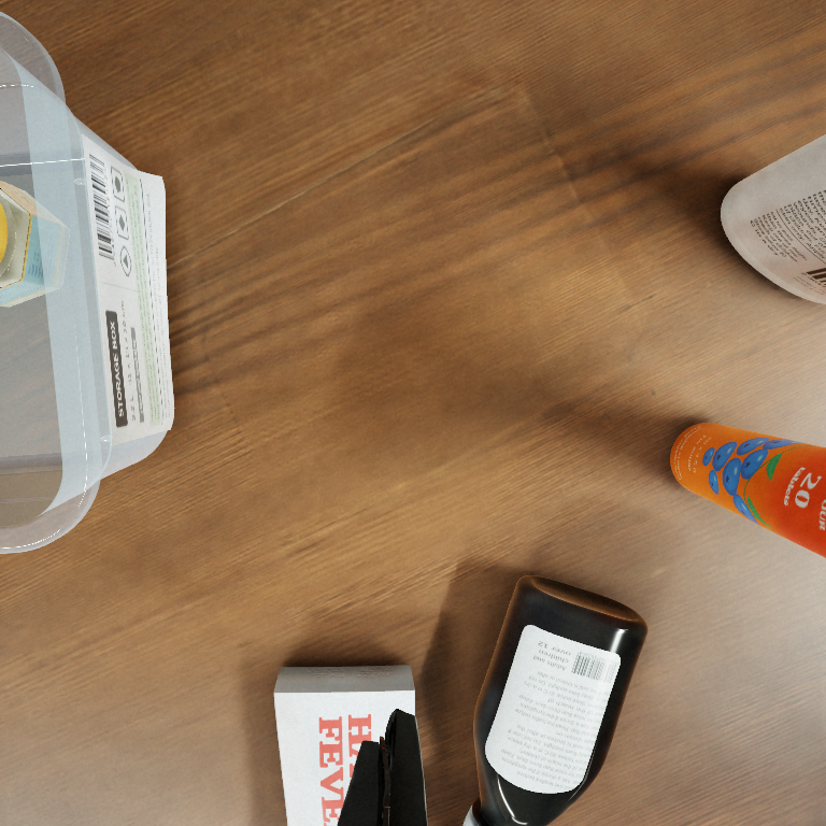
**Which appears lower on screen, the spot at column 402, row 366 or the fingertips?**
The fingertips

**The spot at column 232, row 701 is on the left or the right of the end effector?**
Left

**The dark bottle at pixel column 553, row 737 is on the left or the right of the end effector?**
Right

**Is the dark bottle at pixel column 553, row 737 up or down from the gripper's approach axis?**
Down

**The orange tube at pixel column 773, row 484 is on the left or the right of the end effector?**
Right

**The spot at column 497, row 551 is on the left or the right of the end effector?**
Right

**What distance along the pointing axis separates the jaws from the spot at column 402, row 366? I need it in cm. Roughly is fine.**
Around 17 centimetres

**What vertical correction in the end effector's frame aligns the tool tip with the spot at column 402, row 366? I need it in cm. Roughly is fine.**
2 centimetres down

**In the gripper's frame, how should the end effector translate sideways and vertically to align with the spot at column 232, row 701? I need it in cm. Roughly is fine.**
7 centimetres left, then 14 centimetres down

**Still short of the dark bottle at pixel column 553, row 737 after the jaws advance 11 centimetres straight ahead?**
Nope

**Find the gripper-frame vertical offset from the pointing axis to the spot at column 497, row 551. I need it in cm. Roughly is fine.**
8 centimetres down

